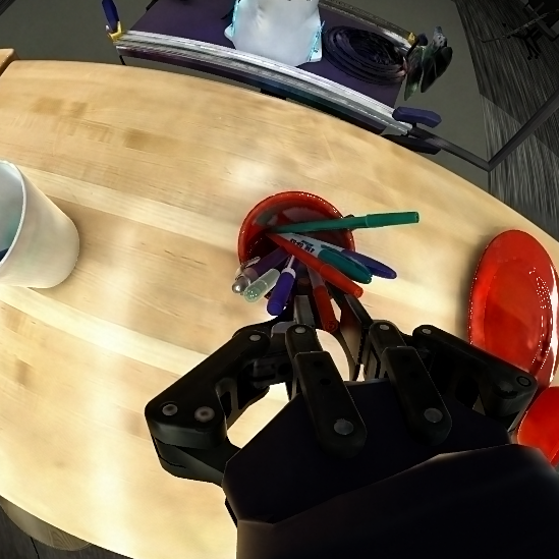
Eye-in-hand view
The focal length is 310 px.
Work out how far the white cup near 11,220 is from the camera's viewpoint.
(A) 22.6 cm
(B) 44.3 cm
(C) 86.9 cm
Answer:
(A)
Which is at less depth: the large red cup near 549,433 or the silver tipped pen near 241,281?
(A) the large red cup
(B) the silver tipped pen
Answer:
(B)
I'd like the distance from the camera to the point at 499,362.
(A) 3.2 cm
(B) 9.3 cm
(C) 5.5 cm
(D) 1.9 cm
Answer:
(B)
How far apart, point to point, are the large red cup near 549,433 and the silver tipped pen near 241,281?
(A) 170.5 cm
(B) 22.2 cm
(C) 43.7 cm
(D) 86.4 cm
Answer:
(C)
